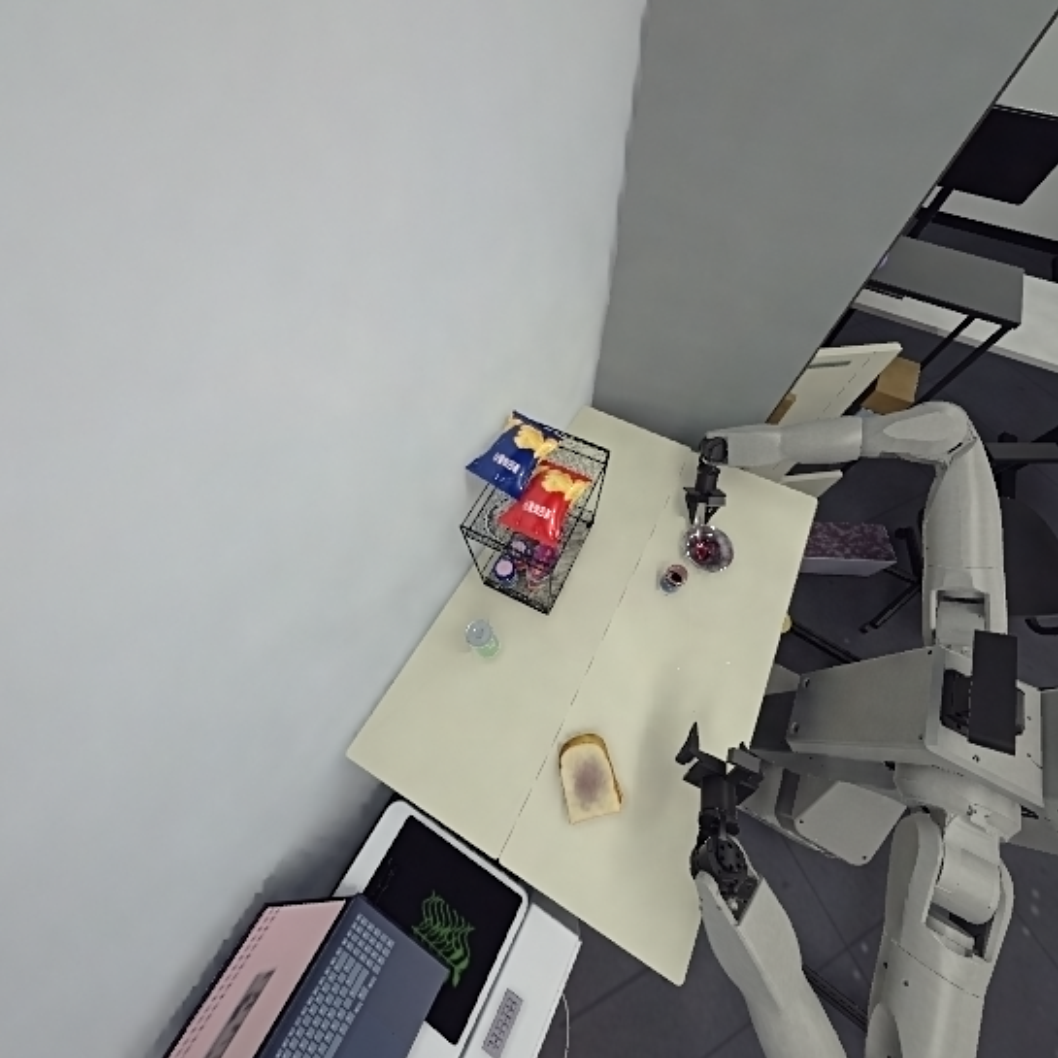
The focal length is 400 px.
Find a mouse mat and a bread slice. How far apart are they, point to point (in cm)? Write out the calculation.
Mouse mat: pixel (461, 913), depth ≈ 90.9 cm
Bread slice: pixel (585, 785), depth ≈ 84.3 cm
Difference across the image ≈ 43.8 cm
Depth difference = 90.9 - 84.3 = 6.6 cm
Distance = √(difference across the image² + depth difference²) = √(43.8² + 6.6²) = 44.3 cm
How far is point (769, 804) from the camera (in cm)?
129.4
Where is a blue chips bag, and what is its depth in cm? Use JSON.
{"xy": [511, 447], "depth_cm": 81.4}
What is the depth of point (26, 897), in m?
0.405
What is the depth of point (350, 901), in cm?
89.3
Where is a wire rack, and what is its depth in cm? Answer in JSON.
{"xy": [525, 600], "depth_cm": 105.7}
